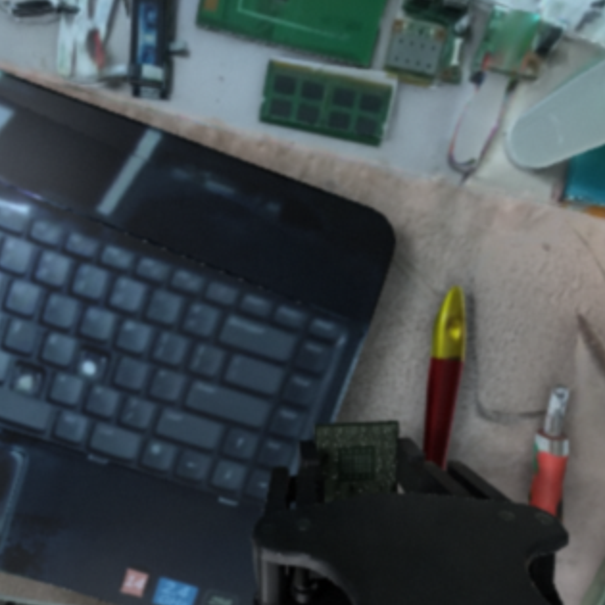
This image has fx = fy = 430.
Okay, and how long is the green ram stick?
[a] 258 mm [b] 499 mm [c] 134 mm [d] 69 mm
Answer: d
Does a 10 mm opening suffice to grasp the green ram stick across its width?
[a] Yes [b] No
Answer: b
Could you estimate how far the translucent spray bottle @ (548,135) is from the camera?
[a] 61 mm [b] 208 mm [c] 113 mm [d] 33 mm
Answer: b
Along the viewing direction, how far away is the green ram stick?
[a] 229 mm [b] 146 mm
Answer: a
